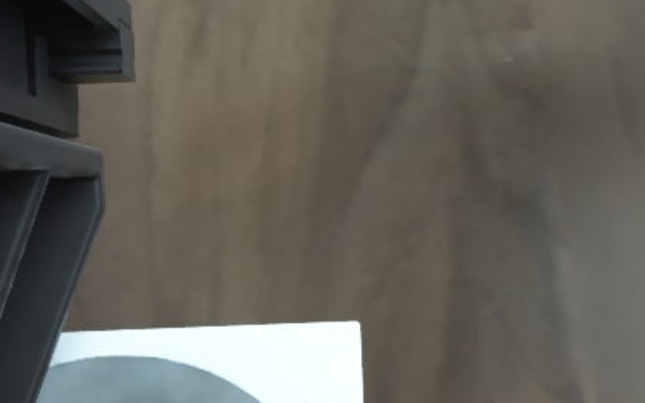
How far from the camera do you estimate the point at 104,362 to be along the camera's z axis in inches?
6.20

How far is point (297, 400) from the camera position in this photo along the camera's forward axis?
0.15 metres

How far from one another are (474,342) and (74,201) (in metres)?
0.17

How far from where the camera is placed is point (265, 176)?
12.73 inches

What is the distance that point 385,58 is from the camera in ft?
1.13

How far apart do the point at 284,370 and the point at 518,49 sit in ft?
0.71

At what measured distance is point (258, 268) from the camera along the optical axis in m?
0.31

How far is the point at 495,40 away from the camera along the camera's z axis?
0.35m

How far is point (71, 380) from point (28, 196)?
4.6 cm

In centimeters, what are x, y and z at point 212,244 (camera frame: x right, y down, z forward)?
(-3.2, 1.3, 31.3)

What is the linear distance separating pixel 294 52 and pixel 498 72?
0.216ft

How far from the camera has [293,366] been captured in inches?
6.05

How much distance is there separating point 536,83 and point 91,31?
8.91 inches

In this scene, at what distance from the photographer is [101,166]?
5.80 inches

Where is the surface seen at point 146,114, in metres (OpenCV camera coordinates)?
(-0.054, -0.027, 0.335)

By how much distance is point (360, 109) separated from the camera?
1.097 ft

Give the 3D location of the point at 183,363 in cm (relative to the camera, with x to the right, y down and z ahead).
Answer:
(-2.0, 2.3, 15.5)
